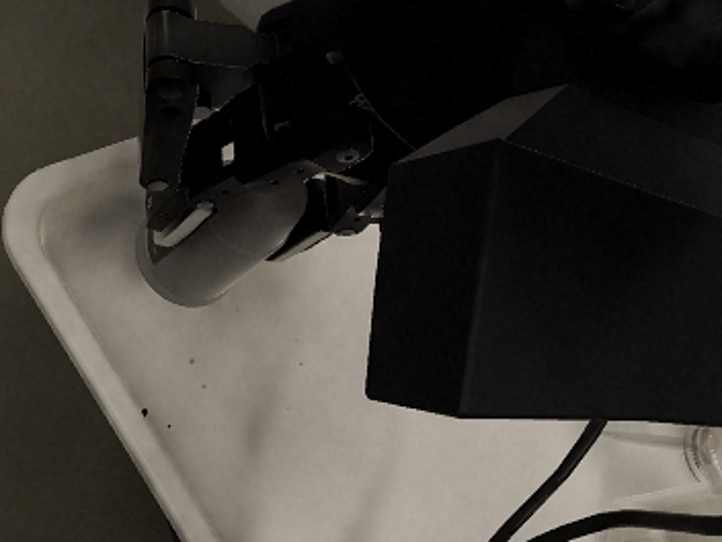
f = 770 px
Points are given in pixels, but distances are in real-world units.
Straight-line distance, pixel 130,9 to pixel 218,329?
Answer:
1.10 metres
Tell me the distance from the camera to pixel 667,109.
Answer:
0.14 metres
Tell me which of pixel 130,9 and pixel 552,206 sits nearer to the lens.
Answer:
pixel 552,206
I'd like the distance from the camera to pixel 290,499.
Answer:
0.34 metres
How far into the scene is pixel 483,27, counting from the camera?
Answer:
0.15 metres
